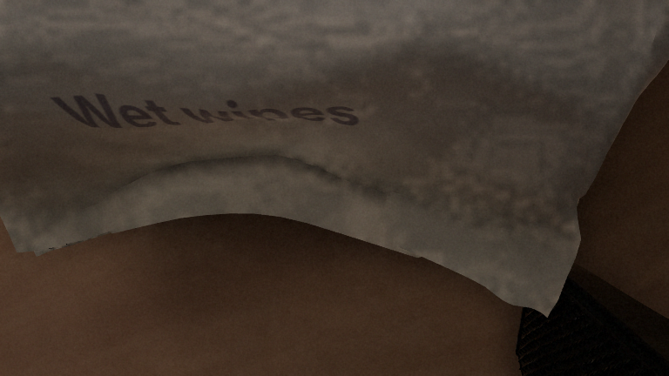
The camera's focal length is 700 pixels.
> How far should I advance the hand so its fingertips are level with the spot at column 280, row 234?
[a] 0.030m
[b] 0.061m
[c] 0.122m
a
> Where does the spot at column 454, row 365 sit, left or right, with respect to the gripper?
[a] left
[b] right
b
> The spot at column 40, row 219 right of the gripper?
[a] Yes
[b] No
b
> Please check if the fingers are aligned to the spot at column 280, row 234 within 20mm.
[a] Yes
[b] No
a
